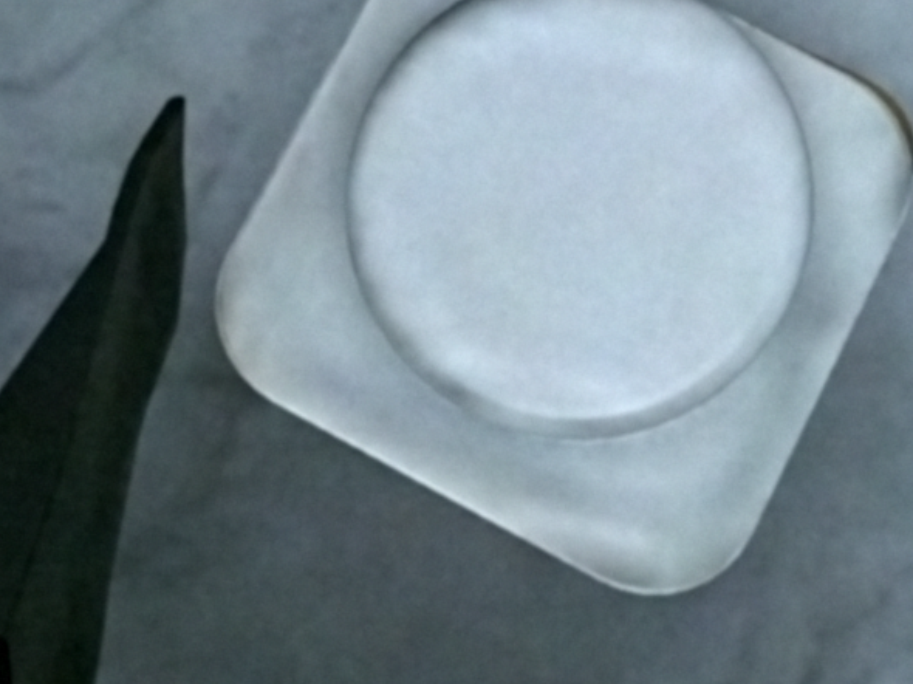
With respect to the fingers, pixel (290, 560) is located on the left.
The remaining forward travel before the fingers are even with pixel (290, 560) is 10.5 cm.
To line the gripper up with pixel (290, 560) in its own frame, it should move 5.5 cm left and 16.1 cm down.
